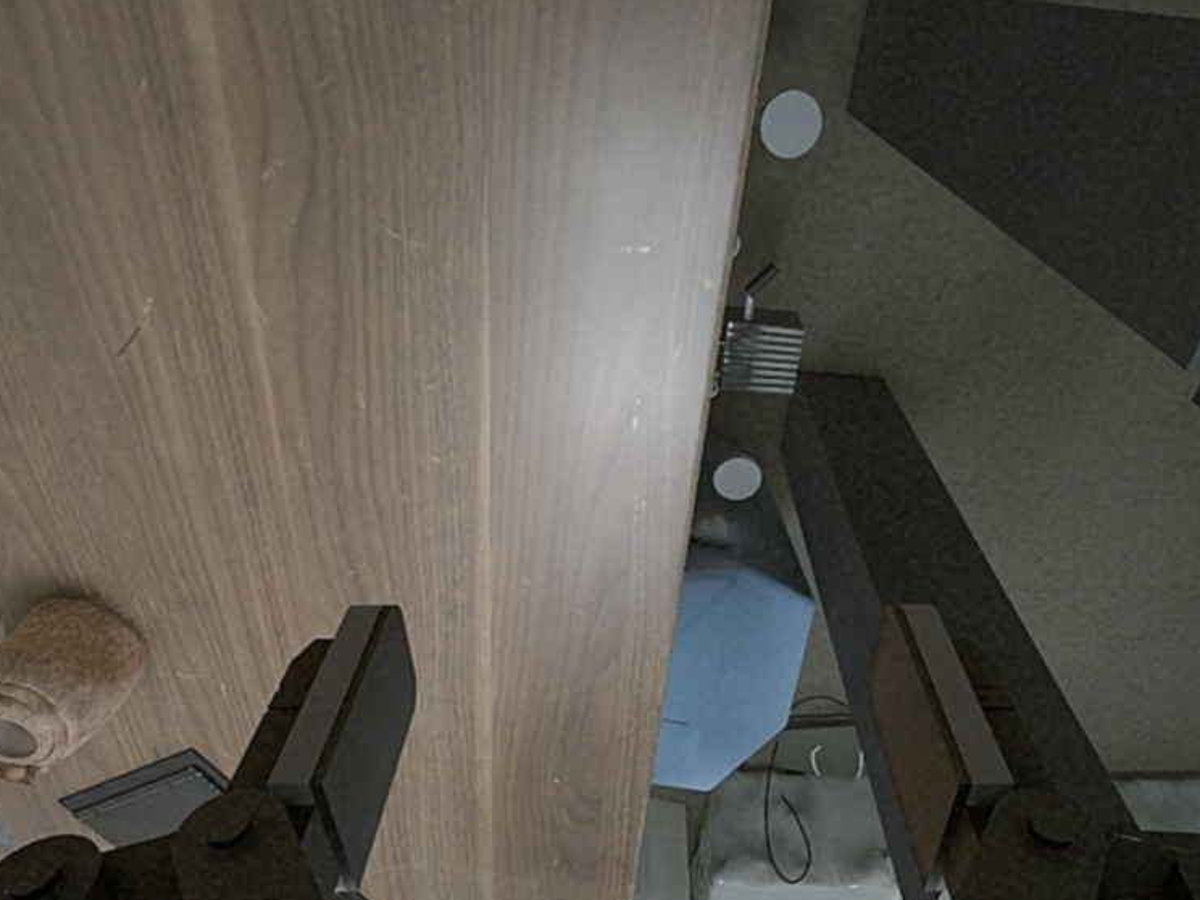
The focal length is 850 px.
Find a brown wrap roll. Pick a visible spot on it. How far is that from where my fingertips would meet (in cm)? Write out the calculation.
Where the fingertips would meet: at (641, 636), depth: about 14.0 cm
Brown wrap roll: at (13, 736), depth: about 46.2 cm
Ahead = object depth - fingertip depth = 46.2 - 14.0 = 32.2 cm
Right of the fingertips: about -34.4 cm
Down from the fingertips: about 8.2 cm
Distance = sqrt(ahead^2 + right^2 + down^2) = sqrt(32.2^2 + (-34.4)^2 + 8.2^2) = 47.8 cm
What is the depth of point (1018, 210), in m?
0.603
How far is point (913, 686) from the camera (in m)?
0.119
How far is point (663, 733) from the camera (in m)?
1.173
